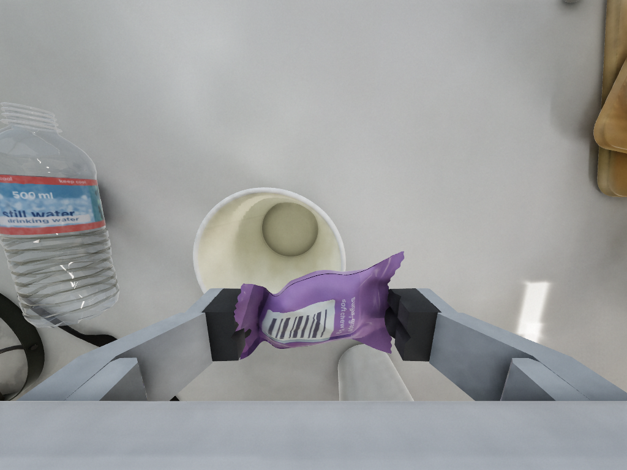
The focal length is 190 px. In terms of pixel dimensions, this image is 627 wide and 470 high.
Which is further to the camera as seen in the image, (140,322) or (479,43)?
(140,322)

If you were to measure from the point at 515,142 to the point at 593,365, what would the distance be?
0.33m

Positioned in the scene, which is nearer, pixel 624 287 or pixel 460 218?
pixel 460 218

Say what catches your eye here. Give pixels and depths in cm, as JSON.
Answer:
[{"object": "clear plastic water bottle", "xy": [33, 234], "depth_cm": 15.8}, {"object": "purple wrapped candy", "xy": [308, 298], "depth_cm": 6.0}]

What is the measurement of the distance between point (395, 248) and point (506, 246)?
0.13 metres

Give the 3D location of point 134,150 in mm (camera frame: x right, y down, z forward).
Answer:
(-186, -88, 199)

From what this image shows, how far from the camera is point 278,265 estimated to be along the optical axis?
0.629ft

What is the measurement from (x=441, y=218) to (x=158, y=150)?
0.31 meters

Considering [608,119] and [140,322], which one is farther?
[140,322]

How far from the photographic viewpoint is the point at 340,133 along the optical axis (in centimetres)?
19.6

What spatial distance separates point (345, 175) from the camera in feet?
0.68

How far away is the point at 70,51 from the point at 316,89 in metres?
0.23

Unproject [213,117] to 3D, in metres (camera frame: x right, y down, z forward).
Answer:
(-0.101, -0.118, 0.192)

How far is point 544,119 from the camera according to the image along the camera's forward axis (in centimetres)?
19.4

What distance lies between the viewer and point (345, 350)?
25.8cm

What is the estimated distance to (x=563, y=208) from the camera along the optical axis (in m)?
0.21

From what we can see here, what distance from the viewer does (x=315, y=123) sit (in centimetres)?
19.4

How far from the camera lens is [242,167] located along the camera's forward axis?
0.668ft
